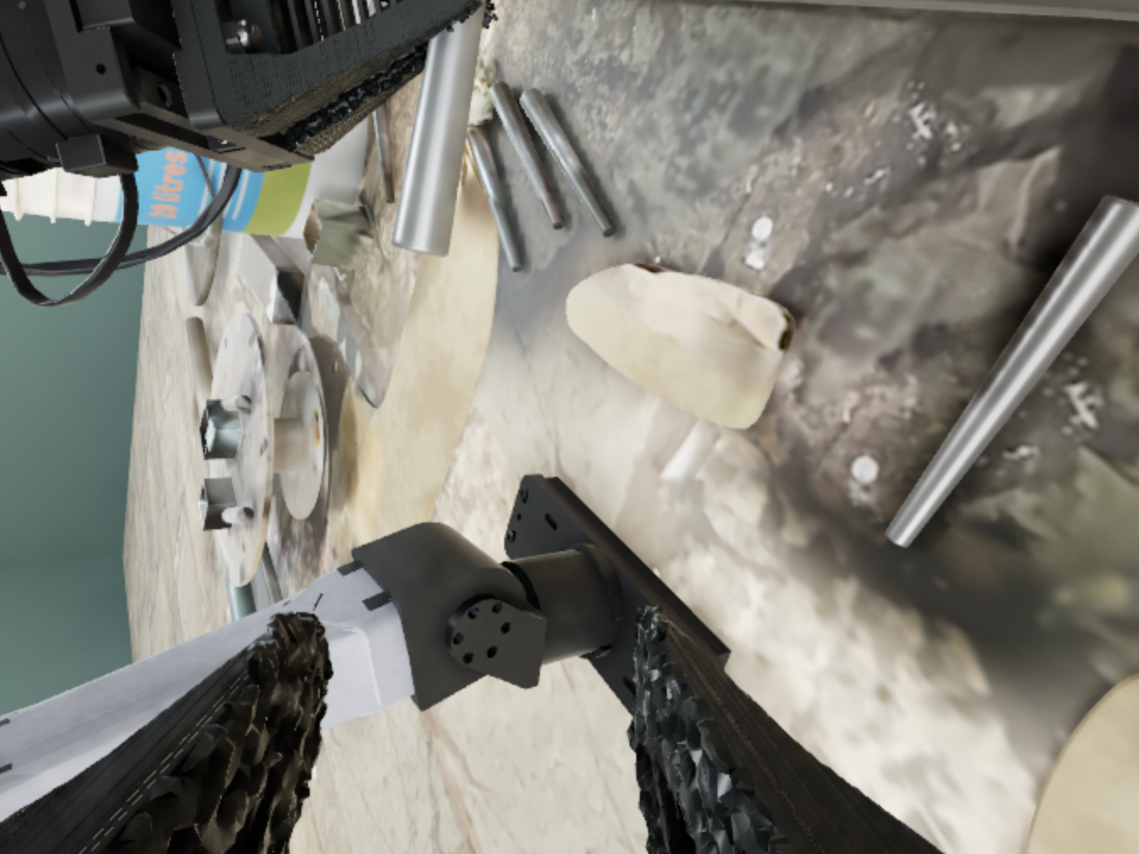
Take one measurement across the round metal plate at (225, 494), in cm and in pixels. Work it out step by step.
Actual size ≈ 16.5 cm
Opposite edges: (201, 448), (326, 450)
Size in pixels = √((326 - 201)² + (450 - 448)²) = 125 px
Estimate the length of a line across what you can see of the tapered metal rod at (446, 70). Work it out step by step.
Actual size ≈ 1.5 cm
Opposite edges: (424, 67), (475, 75)
Size in pixels = √((475 - 424)² + (75 - 67)²) = 52 px
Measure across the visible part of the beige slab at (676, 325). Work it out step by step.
Actual size ≈ 7.3 cm
Opposite edges: (650, 392), (697, 275)
Size in pixels = √((697 - 650)² + (392 - 275)²) = 126 px
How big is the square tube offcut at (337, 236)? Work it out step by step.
Actual size ≈ 7.9 cm
Opposite edges: (332, 267), (344, 202)
Size in pixels = √((344 - 332)² + (267 - 202)²) = 66 px
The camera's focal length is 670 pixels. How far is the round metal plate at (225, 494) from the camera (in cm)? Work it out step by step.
Depth = focal length · actual size / size in pixels = 670 · 16.5 / 125 = 88.4 cm
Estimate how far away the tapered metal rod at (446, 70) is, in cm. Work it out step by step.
Depth = focal length · actual size / size in pixels = 670 · 1.5 / 52 = 19.3 cm
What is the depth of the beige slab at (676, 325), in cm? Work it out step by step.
Depth = focal length · actual size / size in pixels = 670 · 7.3 / 126 = 38.8 cm
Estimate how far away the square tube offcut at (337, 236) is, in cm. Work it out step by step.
Depth = focal length · actual size / size in pixels = 670 · 7.9 / 66 = 80.2 cm
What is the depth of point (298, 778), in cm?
8.4
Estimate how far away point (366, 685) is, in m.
0.310
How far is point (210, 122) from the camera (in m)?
0.184
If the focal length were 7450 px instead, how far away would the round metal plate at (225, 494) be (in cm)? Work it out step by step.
Depth = focal length · actual size / size in pixels = 7450 · 16.5 / 125 = 983.4 cm
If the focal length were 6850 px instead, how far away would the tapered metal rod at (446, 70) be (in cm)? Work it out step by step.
Depth = focal length · actual size / size in pixels = 6850 · 1.5 / 52 = 197.6 cm
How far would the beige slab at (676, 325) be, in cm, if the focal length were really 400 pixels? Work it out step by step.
Depth = focal length · actual size / size in pixels = 400 · 7.3 / 126 = 23.2 cm
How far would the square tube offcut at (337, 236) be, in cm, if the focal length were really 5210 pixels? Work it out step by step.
Depth = focal length · actual size / size in pixels = 5210 · 7.9 / 66 = 623.6 cm
